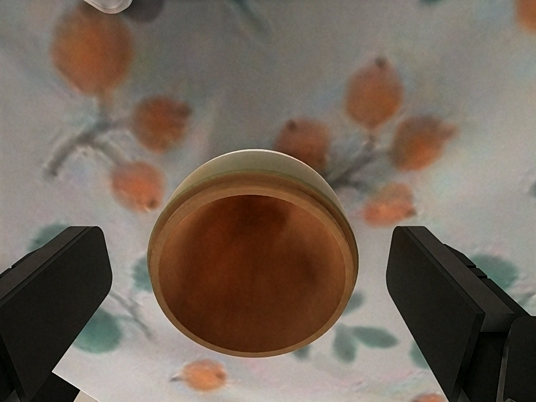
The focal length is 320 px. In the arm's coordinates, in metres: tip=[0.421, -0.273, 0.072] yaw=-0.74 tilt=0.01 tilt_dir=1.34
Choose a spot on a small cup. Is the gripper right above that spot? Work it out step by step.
Small cup: at (272, 239)
Where the gripper would land: (254, 207)
Error right in the image ≈ 0.007 m
Error up in the image ≈ -0.010 m
Image right, in the arm's axes = (cos(yaw), sin(yaw)) = (cos(-0.74), sin(-0.74)) = (0.738, -0.674)
Image up, in the arm's axes = (-sin(yaw), cos(yaw)) = (0.674, 0.738)
Move = error right · image right + error up · image up = 0.007 · (0.738, -0.674) + (-0.010) · (0.674, 0.738) = (-0.002, -0.012) m
Target = tip + move = (0.421, -0.273) + (-0.002, -0.012) = (0.419, -0.285) m
Length of the move = √((-0.002)² + (-0.012)²) = 0.012 m
Lined up (within 0.02 m)? 0.012 < 0.02, so yes
